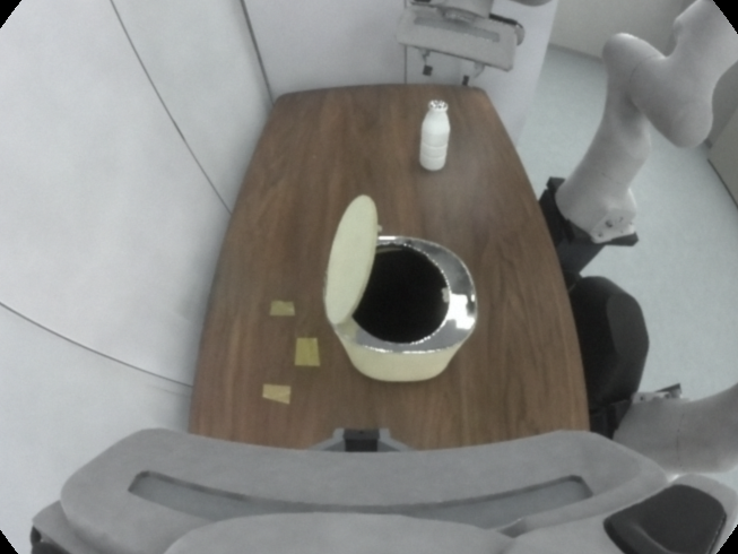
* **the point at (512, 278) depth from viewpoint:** 44.4 cm
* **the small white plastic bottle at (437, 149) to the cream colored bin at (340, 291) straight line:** 39.7 cm
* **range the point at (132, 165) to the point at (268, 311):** 32.0 cm
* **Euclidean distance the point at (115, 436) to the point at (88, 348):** 13.9 cm
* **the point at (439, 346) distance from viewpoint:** 26.4 cm
